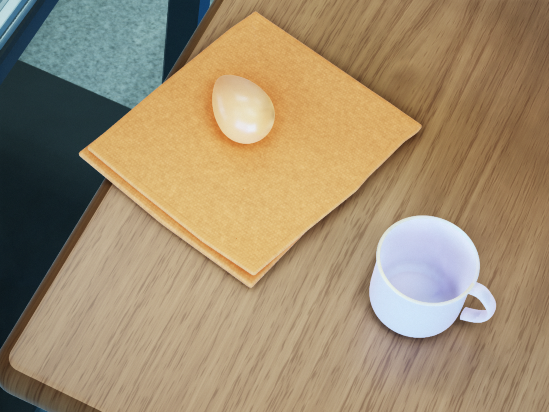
> Give me the direct distance from the surface at (52, 340) to the orange cloth at (316, 140).
0.186 meters
> Estimate the camera's range to the egg at (236, 110).
0.900 meters
> Distance of the egg at (236, 110) relative to the surface at (191, 268)?
0.087 meters
> Please compare the orange cloth at (316, 140) and the surface at (55, 55) and say which is nearer to the camera.
The orange cloth at (316, 140)
> Need depth of the surface at (191, 268) from the camera.
0.888 meters
